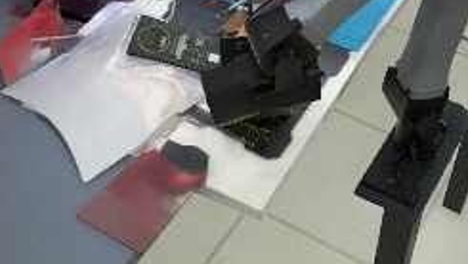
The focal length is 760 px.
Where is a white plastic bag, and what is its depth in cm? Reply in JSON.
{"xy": [121, 113], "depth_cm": 116.2}
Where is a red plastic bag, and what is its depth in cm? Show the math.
Pixel: (23, 62)
Edges: (2, 74), (61, 13)
Apparent size = sqrt((61 - 2)^2 + (74 - 13)^2) = 85 px
Actual size ≈ 14.9 cm
Distance from the camera = focal length * actual size / apparent size = 760 * 14.9 / 85 = 133.2 cm
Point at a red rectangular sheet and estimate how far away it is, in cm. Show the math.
Pixel: (159, 192)
Edges: (108, 235), (184, 145)
Apparent size = sqrt((184 - 108)^2 + (235 - 145)^2) = 118 px
Actual size ≈ 17.7 cm
Distance from the camera = focal length * actual size / apparent size = 760 * 17.7 / 118 = 114.0 cm
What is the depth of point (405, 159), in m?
1.114
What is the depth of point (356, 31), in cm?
132.2
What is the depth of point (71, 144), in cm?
114.1
